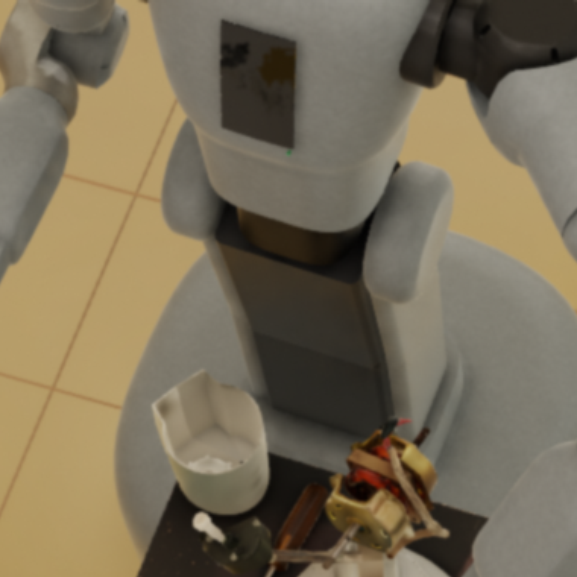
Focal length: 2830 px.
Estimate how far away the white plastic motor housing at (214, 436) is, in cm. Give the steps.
Physical span ≈ 15.0 cm
Endpoints: (190, 376), (245, 511)
Span in the image = √((245 − 190)² + (511 − 376)²) = 146 px
Distance from the camera = focal length × physical span / span in the image = 2830 × 15.0 / 146 = 290.8 cm
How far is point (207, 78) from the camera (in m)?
2.525
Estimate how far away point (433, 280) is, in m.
3.093
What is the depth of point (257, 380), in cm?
330.8
